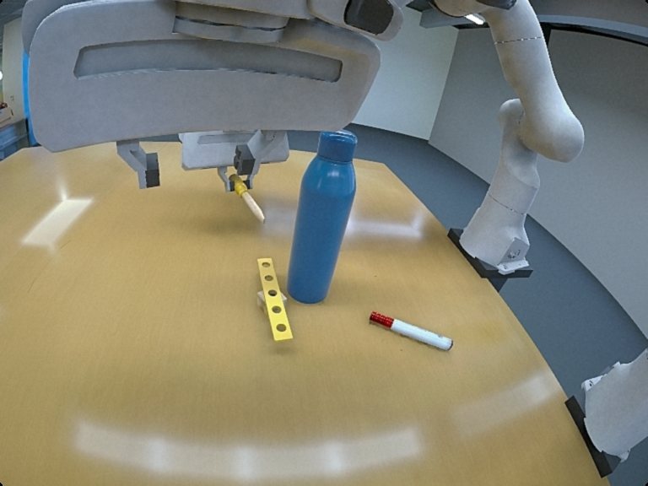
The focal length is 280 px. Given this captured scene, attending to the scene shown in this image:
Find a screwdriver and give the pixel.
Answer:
[242,191]

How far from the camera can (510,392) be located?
1.019 ft

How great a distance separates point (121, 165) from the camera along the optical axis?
695 millimetres

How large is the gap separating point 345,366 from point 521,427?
0.918 feet

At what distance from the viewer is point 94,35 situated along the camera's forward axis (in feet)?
0.202

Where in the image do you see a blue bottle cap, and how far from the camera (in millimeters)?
(327,147), 291 millimeters

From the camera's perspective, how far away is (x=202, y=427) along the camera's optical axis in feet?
0.739

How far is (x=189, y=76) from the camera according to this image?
0.104 metres

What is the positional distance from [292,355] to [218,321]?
0.110 meters

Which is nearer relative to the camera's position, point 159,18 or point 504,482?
point 159,18

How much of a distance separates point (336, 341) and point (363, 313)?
72mm

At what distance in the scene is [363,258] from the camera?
531 millimetres

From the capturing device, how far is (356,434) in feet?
0.831

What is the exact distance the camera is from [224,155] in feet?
1.435

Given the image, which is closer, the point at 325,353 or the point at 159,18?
the point at 159,18

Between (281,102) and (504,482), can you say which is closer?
(281,102)

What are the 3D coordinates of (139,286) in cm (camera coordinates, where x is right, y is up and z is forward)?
(-28.3, -6.7, 35.8)

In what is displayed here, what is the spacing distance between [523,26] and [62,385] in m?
0.879

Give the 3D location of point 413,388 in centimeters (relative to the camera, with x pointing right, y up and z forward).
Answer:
(11.5, -18.8, 31.2)
